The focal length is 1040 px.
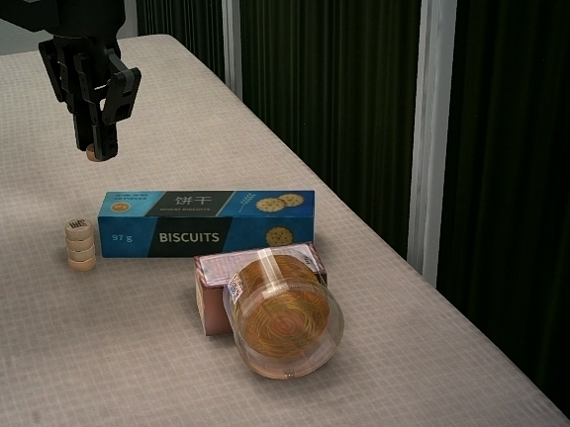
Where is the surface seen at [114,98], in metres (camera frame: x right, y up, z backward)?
(-0.150, 0.102, -0.915)

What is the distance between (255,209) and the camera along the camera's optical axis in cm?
94.9

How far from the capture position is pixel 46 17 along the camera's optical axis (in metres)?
0.850

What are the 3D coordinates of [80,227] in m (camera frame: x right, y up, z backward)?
(-0.183, -0.013, -0.931)

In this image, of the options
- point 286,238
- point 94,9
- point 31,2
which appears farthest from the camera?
point 286,238

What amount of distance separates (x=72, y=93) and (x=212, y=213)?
17.3 cm

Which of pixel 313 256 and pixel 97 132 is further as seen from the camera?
pixel 97 132

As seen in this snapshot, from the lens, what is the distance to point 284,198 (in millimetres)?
967

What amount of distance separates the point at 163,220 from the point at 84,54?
0.164 metres

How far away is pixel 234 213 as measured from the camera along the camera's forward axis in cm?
94.3

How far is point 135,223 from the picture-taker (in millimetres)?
944

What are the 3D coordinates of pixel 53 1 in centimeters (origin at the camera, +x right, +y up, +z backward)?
(-18.9, 17.4, -85.0)

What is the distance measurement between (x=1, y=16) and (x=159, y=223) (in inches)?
8.93

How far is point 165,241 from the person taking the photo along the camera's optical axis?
0.954 meters

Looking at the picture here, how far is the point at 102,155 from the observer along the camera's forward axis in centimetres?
97.6

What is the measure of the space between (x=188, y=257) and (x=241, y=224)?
2.48 inches

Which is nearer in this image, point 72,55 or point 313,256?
point 313,256

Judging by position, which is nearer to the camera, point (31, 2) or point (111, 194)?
point (31, 2)

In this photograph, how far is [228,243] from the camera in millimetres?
955

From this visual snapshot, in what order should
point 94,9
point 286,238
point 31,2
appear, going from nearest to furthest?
point 31,2, point 94,9, point 286,238

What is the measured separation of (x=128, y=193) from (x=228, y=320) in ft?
0.636

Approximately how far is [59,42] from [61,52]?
18 mm

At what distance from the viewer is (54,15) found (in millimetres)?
855
